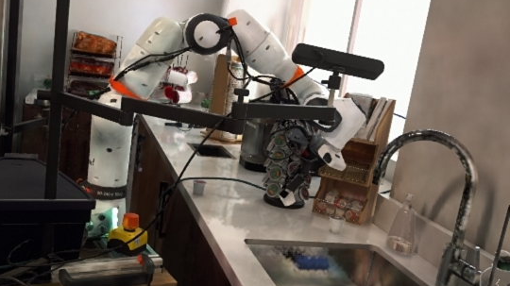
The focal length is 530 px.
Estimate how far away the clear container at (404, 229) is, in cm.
154.2
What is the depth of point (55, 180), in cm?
120.9
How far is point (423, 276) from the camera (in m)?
1.380
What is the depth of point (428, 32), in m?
1.613
